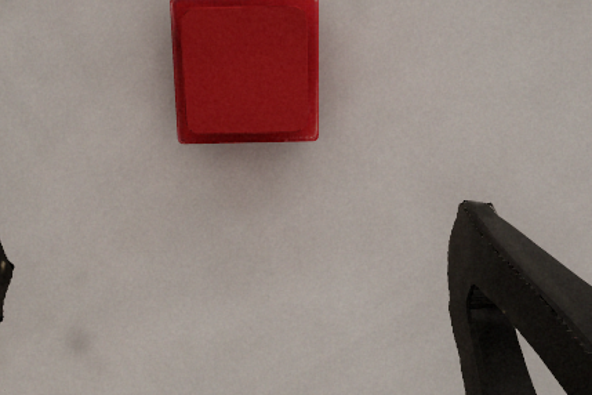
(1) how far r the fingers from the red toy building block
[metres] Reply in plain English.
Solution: Approximately 0.039 m.
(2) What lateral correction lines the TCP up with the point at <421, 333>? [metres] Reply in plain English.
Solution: Around 0.056 m to the right.
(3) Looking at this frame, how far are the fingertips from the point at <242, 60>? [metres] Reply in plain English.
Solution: Distance is 0.040 m.
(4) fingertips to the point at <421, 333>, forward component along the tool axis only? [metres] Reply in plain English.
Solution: 0.033 m along the approach axis.
